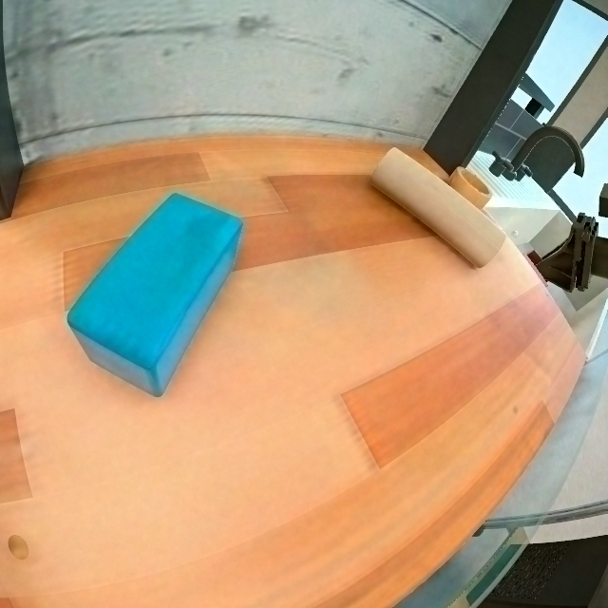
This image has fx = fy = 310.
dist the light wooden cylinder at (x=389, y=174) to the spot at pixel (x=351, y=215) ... 1.5 in
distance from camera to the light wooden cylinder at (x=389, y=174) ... 6.7 in
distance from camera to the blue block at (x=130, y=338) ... 2.6 in
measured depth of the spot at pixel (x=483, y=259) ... 6.5 in
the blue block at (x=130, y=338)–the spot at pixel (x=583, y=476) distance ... 59.8 in
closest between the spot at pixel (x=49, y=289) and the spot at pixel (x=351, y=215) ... the spot at pixel (x=49, y=289)
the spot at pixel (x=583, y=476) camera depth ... 30.1 in
